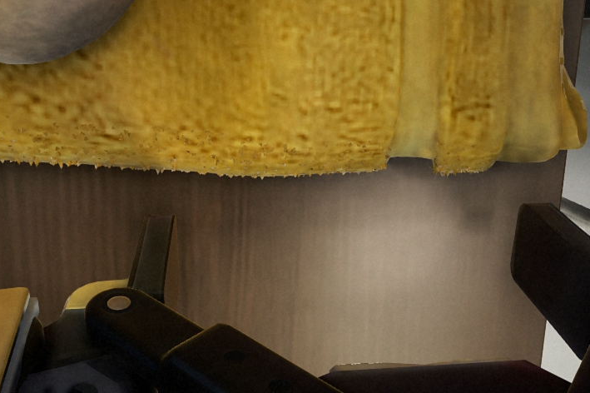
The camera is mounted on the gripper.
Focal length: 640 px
By how much, and which way, is the spot at pixel column 535, row 188 off to the side of the gripper?
Answer:
Right: 5.7 cm
How far from the camera would you say the spot at pixel column 535, row 188 is?
Answer:
18.1 cm
how far ahead of the gripper tips is the spot at pixel column 243, row 178 along its axis
Answer:
0.5 cm
Gripper-frame vertical error to the spot at pixel column 535, row 188?
Answer:
Up: 0.5 cm
What planar move lines the claw up with the spot at pixel column 243, row 178, no forward motion?
Answer:
Left: 2.6 cm / up: 1.1 cm
